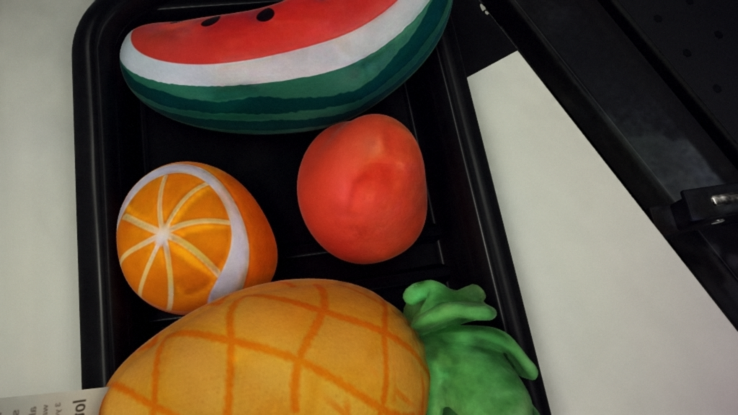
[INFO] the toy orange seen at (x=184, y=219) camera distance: 19.5 cm
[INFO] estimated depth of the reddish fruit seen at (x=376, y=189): 20.5 cm
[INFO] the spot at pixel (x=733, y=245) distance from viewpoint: 31.7 cm
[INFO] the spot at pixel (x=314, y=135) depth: 26.3 cm
